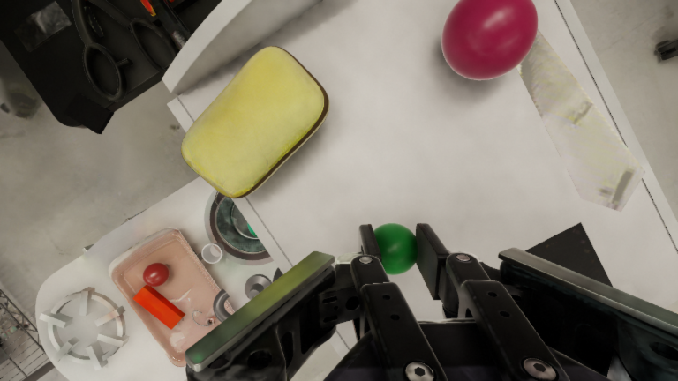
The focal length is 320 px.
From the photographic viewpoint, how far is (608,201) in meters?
0.217

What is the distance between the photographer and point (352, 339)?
0.737ft

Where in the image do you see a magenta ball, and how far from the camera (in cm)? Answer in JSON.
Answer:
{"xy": [500, 47], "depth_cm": 16.4}

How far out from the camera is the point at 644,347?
7.8 centimetres

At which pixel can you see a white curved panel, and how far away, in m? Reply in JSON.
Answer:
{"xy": [188, 70], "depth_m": 0.189}

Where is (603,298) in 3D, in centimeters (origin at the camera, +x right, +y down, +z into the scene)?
(7.7, 3.2, 9.3)

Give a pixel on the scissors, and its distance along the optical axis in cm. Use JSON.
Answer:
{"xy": [79, 7], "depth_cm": 31.3}

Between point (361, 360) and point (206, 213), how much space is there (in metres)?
0.552

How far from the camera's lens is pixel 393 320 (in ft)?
0.273

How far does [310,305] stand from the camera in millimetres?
115

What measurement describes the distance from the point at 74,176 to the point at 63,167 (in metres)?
0.048

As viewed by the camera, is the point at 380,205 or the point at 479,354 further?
the point at 380,205

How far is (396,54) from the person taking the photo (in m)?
0.208

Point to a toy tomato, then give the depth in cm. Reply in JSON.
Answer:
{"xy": [159, 270], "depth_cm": 53.4}

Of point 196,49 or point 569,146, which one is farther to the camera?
point 569,146

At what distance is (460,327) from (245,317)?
0.197 ft

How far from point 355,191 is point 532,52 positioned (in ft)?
0.484

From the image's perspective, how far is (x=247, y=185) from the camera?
17.7 centimetres

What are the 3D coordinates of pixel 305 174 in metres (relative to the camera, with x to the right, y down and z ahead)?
(-0.022, -0.011, 0.214)

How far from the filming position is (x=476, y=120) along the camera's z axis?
212 millimetres

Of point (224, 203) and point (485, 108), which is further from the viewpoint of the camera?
point (224, 203)

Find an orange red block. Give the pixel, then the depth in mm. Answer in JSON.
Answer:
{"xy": [158, 304], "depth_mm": 556}
